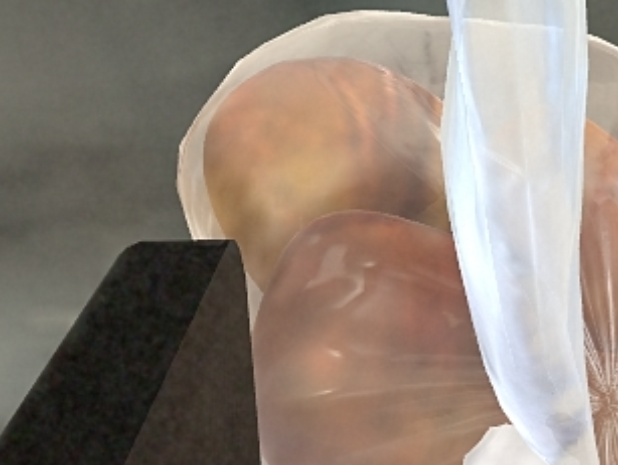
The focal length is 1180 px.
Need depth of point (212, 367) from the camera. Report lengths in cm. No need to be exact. 6
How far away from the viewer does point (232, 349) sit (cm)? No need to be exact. 7
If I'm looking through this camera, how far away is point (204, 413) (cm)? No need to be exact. 6
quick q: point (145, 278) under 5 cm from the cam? No
